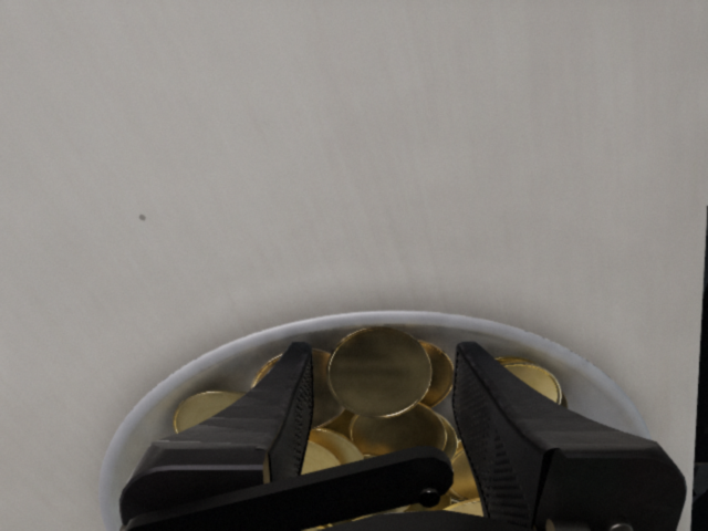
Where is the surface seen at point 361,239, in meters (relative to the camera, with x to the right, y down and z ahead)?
(0.002, -0.007, 0.146)

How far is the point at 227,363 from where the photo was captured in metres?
0.162

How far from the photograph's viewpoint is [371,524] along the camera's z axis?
65 mm

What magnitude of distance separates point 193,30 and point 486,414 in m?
0.114

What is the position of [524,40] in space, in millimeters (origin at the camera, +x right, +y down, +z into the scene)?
(40, -53, 119)

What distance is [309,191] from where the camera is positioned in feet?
0.452

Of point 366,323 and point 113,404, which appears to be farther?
point 113,404

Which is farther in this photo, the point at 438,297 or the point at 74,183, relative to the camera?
the point at 438,297

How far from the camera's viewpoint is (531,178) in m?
0.137

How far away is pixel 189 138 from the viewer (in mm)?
129

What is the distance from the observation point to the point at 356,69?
0.399ft

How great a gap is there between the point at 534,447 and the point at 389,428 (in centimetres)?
9.0

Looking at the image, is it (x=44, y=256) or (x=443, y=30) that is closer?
(x=443, y=30)

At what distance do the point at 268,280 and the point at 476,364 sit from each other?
6.5 centimetres

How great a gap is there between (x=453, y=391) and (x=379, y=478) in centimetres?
8.6

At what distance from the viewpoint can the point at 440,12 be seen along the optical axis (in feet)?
0.379

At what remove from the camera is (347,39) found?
11.8 centimetres
